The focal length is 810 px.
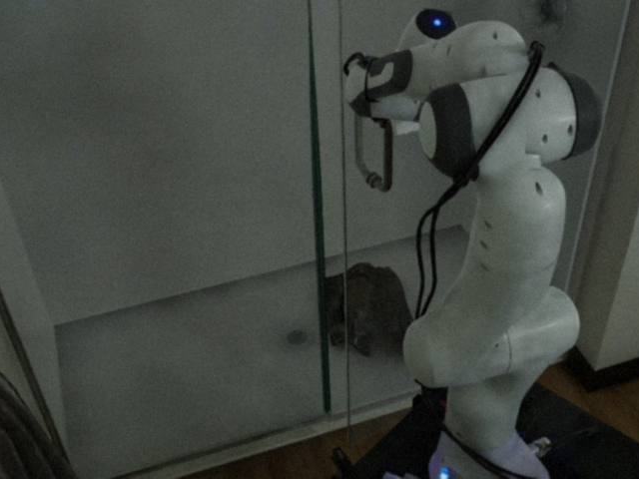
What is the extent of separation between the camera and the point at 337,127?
8.749 feet

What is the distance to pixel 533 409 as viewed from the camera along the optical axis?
1523 mm

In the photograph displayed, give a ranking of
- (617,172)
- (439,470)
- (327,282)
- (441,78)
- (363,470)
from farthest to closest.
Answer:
1. (327,282)
2. (617,172)
3. (363,470)
4. (439,470)
5. (441,78)

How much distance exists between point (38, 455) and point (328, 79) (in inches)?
64.39

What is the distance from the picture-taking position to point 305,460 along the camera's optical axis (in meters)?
2.334

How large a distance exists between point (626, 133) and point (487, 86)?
1.221 m

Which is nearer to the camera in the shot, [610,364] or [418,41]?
[418,41]

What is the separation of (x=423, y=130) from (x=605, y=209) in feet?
4.542

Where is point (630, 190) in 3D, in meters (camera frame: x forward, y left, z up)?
(2.048, -0.791, 0.126)

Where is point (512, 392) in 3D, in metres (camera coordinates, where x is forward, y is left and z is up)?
(1.159, -0.277, -0.220)

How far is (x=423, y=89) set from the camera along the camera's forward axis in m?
1.123

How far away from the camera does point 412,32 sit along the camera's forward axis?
51.64 inches

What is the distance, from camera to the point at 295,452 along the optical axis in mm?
2357

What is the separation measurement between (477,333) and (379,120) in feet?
2.125

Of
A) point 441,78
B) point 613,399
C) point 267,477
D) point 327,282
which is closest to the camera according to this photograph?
point 441,78

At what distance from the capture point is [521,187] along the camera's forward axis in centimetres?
91.9

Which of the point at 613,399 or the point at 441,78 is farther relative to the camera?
the point at 613,399

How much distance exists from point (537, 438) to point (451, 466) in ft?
0.929

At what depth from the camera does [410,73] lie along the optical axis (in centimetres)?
113.2

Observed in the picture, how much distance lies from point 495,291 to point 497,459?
366 millimetres

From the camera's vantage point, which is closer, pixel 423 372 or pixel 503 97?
pixel 503 97

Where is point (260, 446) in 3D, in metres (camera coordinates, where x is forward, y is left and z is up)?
(2.368, 0.173, -0.604)

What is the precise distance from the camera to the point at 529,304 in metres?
1.016
